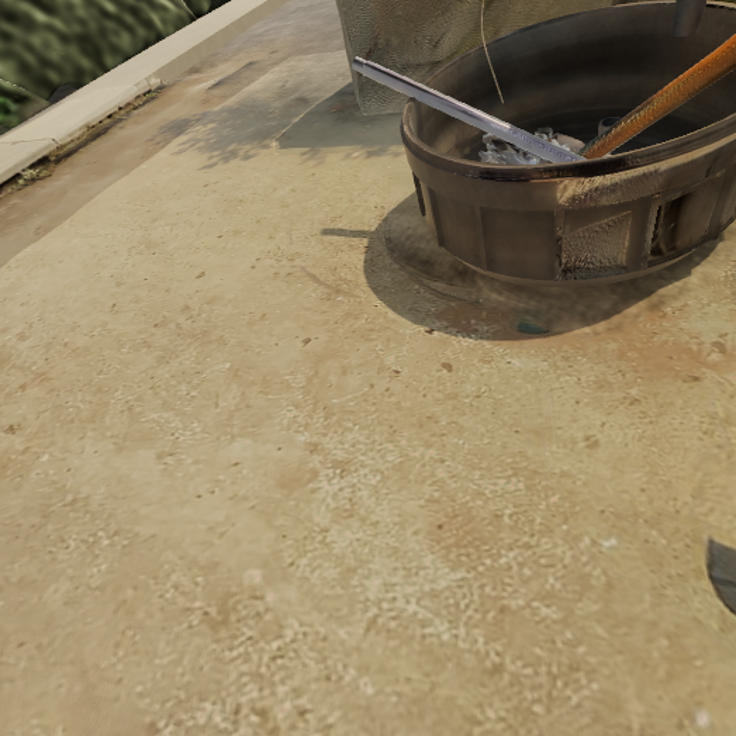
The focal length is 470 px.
how far apart the long silver bar at [498, 128] and the point at [577, 55] 20.6 cm or so.
how far away is the long silver bar at [498, 128] from the camera in this shot About 52.3 cm from the camera.
How far back from the lens is the point at [515, 138]? Approximately 52.0 cm.
Between the point at [594, 254] and the point at [577, 55], how much farther out is the latter? Around 16.2 cm deeper.
